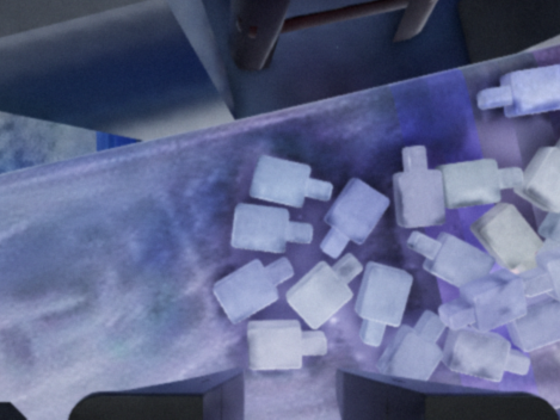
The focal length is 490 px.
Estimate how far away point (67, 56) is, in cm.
25.2
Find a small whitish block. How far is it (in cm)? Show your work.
Location: (319, 290)
Opposite edges: (298, 313), (357, 260)
Span in pixels = sqrt((357 - 298)^2 + (313 - 260)^2) = 79 px
Real span: about 3.2 cm
Depth = focal length * real span / span in pixels = 490 * 3.2 / 79 = 19.8 cm
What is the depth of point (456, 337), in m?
0.197
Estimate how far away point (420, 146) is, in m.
0.195
